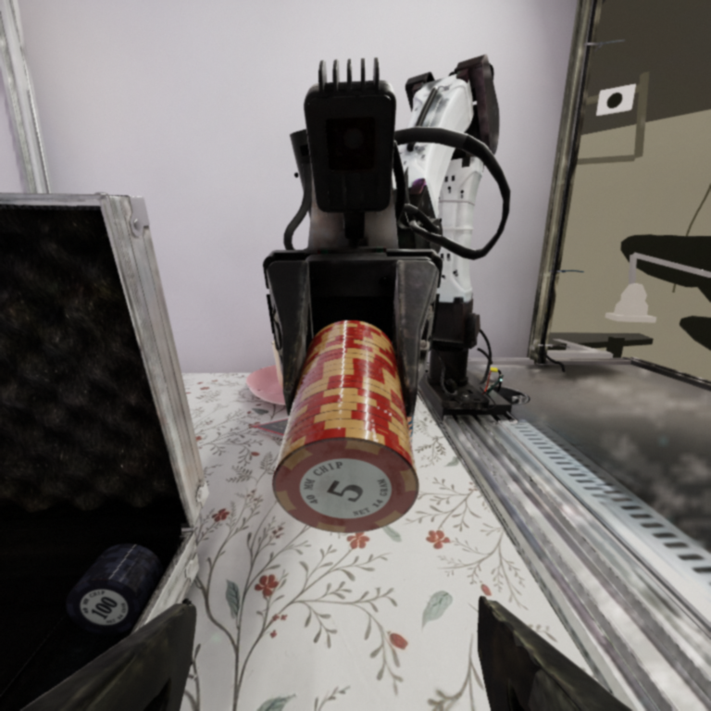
### depth check: the surface at (216, 243) beyond the surface at (190, 679)?
Yes

### Say whether the surface at (81, 625) sits closer to the lens than the surface at (617, 392) does.
Yes

### The surface at (404, 27) is less than 20 inches from camera, true?
No

### How far away from the viewer does the surface at (686, 383) sit?
~24.5 inches

### Give me the depth of the surface at (342, 479).
~3.4 inches

